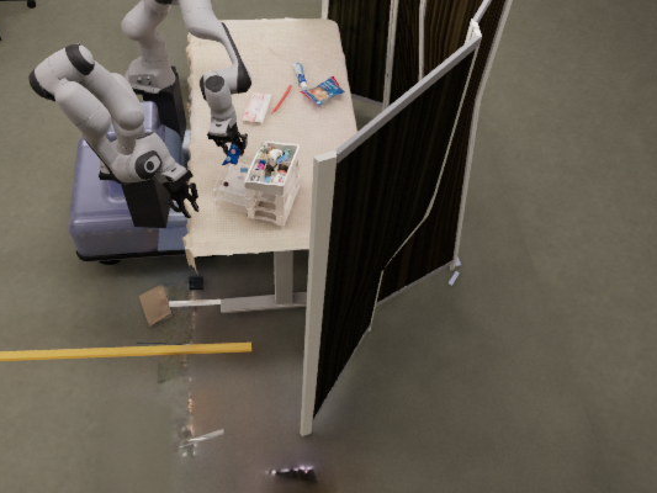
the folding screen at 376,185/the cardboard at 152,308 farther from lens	The cardboard.
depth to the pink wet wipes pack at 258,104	2.92 m.
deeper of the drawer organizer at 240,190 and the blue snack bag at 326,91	The blue snack bag.
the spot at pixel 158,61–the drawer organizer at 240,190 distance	0.74 m.
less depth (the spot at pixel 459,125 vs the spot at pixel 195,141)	The spot at pixel 459,125.
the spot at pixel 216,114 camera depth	2.35 m.
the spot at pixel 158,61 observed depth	2.85 m.
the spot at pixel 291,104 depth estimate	2.97 m.
